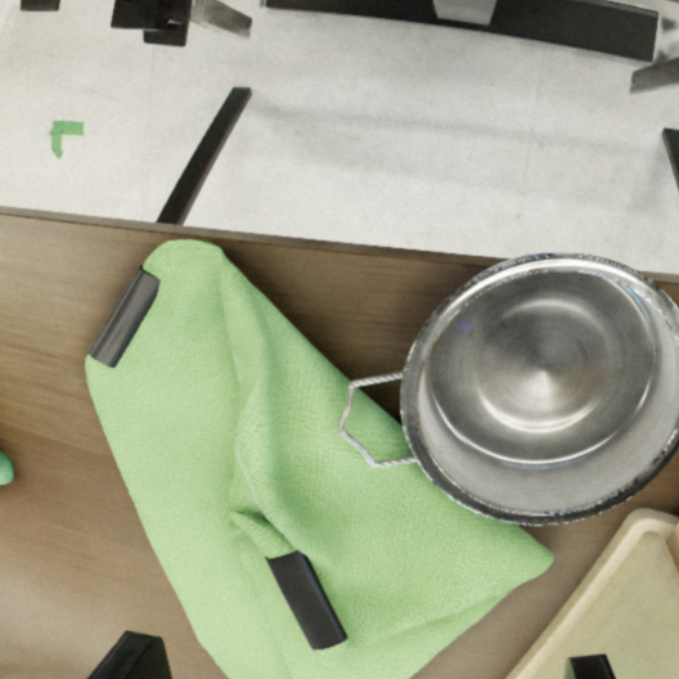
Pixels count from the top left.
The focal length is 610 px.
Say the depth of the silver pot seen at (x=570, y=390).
0.216 m.
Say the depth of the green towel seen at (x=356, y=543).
0.249 m.
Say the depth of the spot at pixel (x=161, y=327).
0.238 m.
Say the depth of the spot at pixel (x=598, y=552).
0.243 m.
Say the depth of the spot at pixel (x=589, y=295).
0.202 m.
